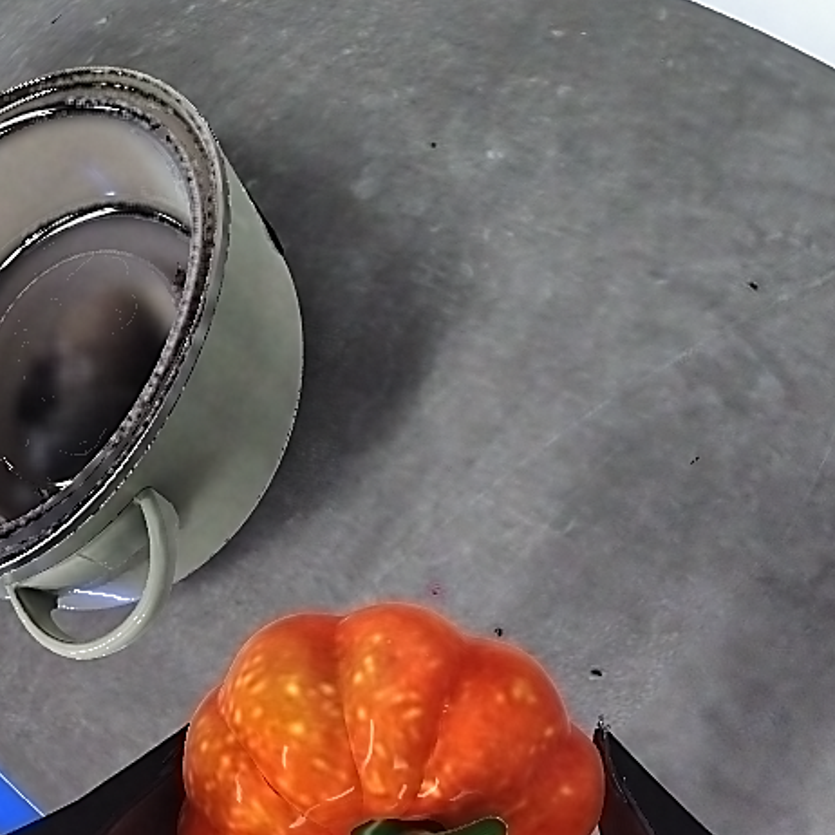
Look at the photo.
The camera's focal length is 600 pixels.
Q1. How far left or right of the fingertips is the green pot at [44, 422]?
a. left by 7.6 inches
b. right by 7.6 inches
A1. a. left by 7.6 inches

Q2. The green pot at [44, 422]: does the gripper go up or down in its camera picture to point straight at it?
a. up
b. down
A2. a. up

Q3. The green pot at [44, 422]: how far in front of the fingers, along the direction the hand points?
a. 5.9 inches
b. 9.8 inches
c. 26.8 inches
d. 16.2 inches
A3. a. 5.9 inches

